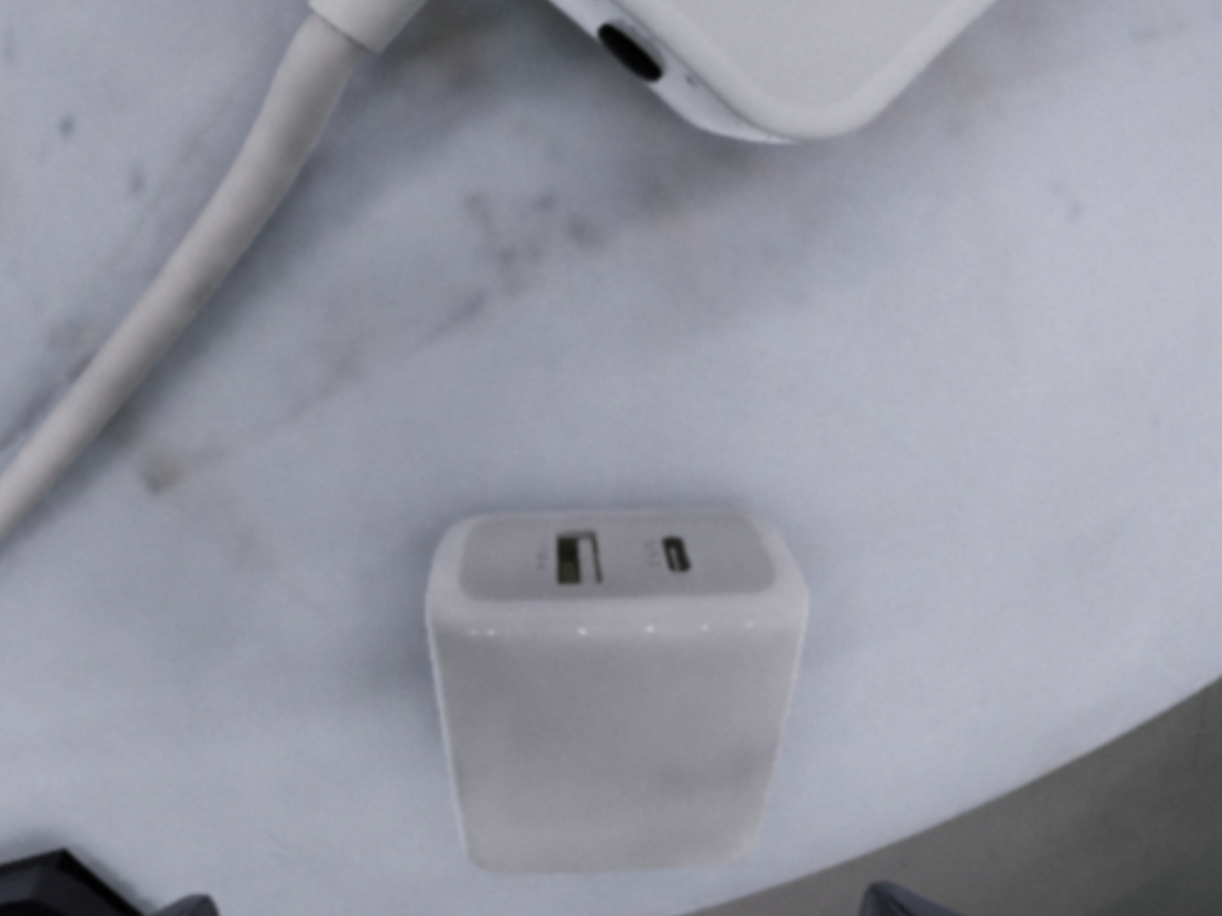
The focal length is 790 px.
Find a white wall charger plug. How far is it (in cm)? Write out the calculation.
Location: (596, 730)
Edges: (437, 695), (793, 686)
Apparent span = √((793 - 437)² + (695 - 686)²) = 356 px
Physical span ≈ 4.4 cm
Distance from the camera = focal length · physical span / apparent span = 790 · 4.4 / 356 = 9.8 cm
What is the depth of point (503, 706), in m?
0.093
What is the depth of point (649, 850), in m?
0.107
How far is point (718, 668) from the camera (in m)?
0.091
